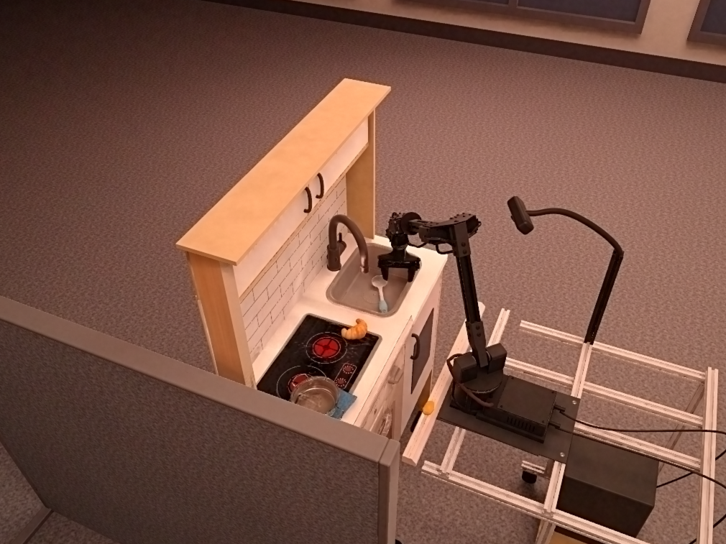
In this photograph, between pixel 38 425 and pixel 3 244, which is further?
pixel 3 244

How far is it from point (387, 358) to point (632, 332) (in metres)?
1.294

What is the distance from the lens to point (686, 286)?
8.149 ft

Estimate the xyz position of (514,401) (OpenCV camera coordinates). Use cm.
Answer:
(29.3, 25.0, 123.7)

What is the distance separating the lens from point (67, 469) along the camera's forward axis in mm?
1519

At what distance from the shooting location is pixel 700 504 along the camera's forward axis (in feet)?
3.753

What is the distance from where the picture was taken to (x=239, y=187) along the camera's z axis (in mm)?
1134

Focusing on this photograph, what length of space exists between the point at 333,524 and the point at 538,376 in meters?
0.562

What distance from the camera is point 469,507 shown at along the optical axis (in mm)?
1817

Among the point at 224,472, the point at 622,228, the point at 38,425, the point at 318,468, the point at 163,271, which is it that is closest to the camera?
the point at 318,468

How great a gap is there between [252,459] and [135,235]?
1.917 meters

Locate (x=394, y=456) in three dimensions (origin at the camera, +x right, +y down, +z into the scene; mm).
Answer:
(45, 264, 915)

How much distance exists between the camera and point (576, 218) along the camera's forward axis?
1.194 m

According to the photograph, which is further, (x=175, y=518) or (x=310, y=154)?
(x=175, y=518)

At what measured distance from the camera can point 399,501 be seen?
183.4 centimetres

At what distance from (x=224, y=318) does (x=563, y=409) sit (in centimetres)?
66.8

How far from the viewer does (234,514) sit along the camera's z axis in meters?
1.262
